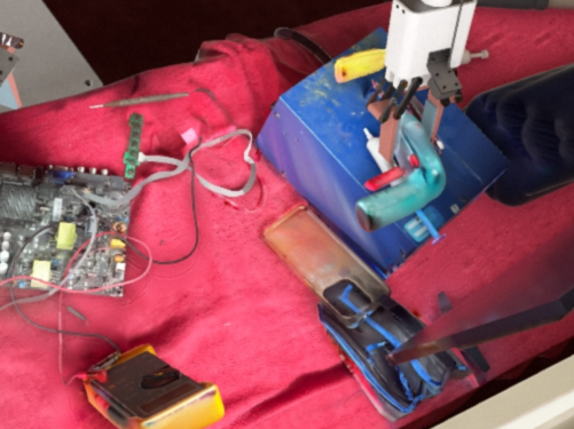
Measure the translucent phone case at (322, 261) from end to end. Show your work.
True span ≈ 16.6 cm
Opposite edges: (279, 218), (373, 312)
Span in pixels = √((373 - 279)² + (312 - 218)²) = 133 px
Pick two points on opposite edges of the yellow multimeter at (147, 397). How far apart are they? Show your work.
True span ≈ 8.3 cm
Opposite edges: (118, 427), (177, 368)
Span in pixels = √((177 - 118)² + (427 - 368)²) = 83 px
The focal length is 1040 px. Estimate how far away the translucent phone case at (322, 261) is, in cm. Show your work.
Distance = focal length · true span / span in pixels = 1040 · 16.6 / 133 = 129.8 cm
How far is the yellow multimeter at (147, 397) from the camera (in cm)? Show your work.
Distance = focal length · true span / span in pixels = 1040 · 8.3 / 83 = 104.0 cm
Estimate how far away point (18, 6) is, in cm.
175.7
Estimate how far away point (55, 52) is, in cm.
173.9
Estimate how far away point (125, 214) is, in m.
1.255
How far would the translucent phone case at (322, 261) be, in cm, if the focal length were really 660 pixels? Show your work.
Distance = focal length · true span / span in pixels = 660 · 16.6 / 133 = 82.4 cm
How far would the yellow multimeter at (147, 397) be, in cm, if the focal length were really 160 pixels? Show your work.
Distance = focal length · true span / span in pixels = 160 · 8.3 / 83 = 16.0 cm
